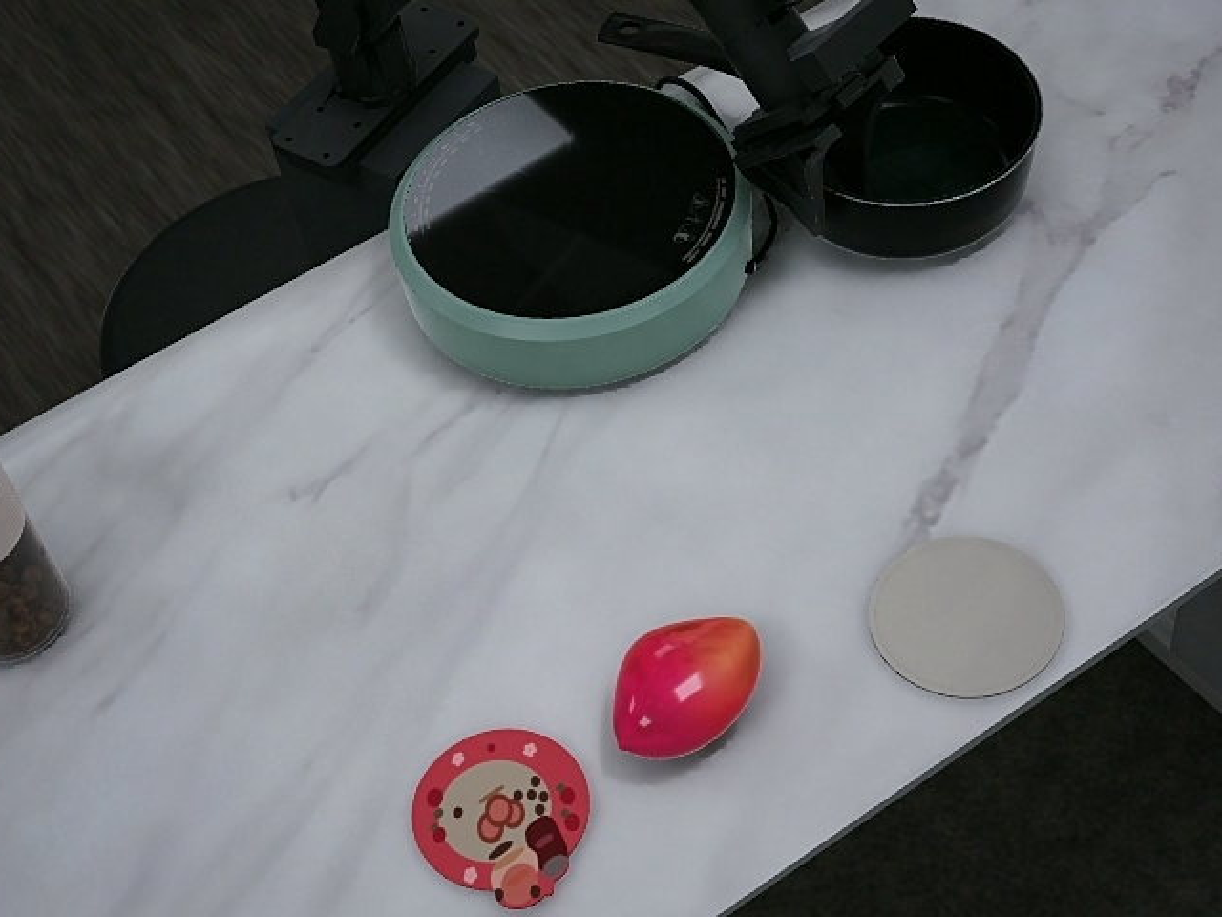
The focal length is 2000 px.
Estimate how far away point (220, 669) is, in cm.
132.6
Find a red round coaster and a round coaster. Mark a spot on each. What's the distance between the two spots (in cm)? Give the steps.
Red round coaster: at (484, 837), depth ~ 121.9 cm
Round coaster: at (990, 619), depth ~ 127.2 cm
Offset across the image ~ 34.4 cm
Depth offset = 127.2 - 121.9 = 5.3 cm
Total distance = sqrt(offset across the image**2 + depth offset**2) = sqrt(34.4**2 + 5.3**2) = 34.8 cm
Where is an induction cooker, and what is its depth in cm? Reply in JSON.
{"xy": [529, 195], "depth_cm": 146.7}
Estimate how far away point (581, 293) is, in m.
1.400
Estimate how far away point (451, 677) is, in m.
1.299
